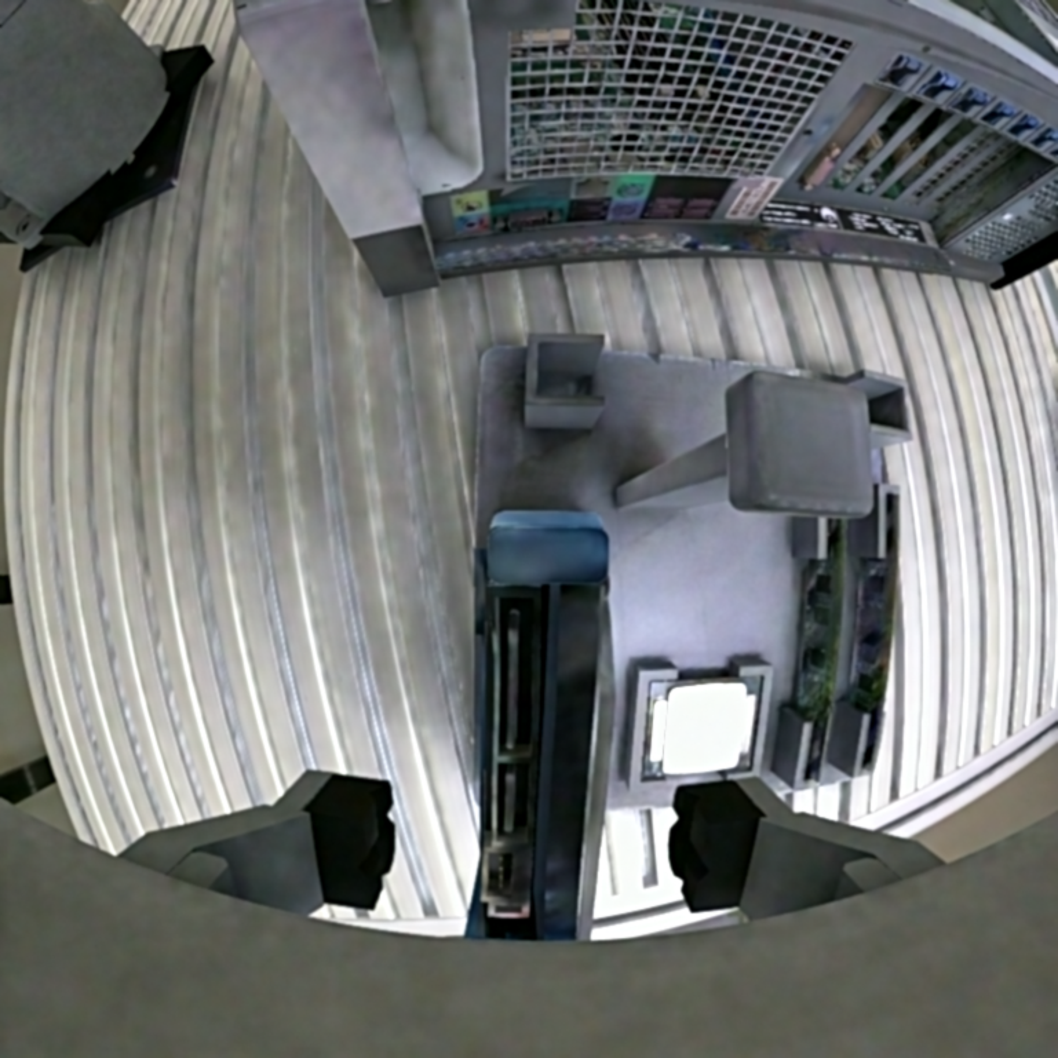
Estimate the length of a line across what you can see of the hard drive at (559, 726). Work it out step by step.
True size ≈ 2.1 cm
Edges: (480, 724), (612, 728)
Size in pixels = √((612 - 480)² + (728 - 724)²) = 132 px
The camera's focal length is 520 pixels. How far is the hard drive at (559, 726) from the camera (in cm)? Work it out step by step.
Depth = focal length × true size / size in pixels = 520 × 2.1 / 132 = 8.3 cm
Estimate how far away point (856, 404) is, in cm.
9.0
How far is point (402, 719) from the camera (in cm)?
23.0
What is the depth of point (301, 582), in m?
0.230
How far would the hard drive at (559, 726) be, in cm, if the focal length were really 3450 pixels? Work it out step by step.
Depth = focal length × true size / size in pixels = 3450 × 2.1 / 132 = 54.9 cm
